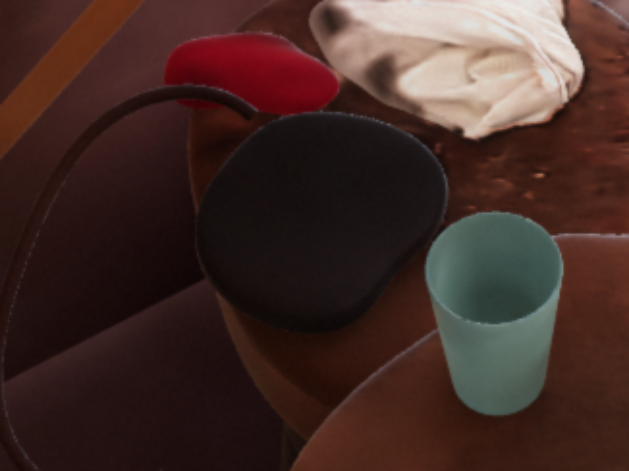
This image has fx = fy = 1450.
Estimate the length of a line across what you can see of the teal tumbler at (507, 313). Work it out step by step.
Physical size ≈ 6.7 cm
Endpoints: (434, 313), (555, 313)
Size in pixels = 555 − 434 = 121 px
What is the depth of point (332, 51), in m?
1.251
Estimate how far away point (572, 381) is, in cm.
90.6
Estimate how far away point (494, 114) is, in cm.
122.0
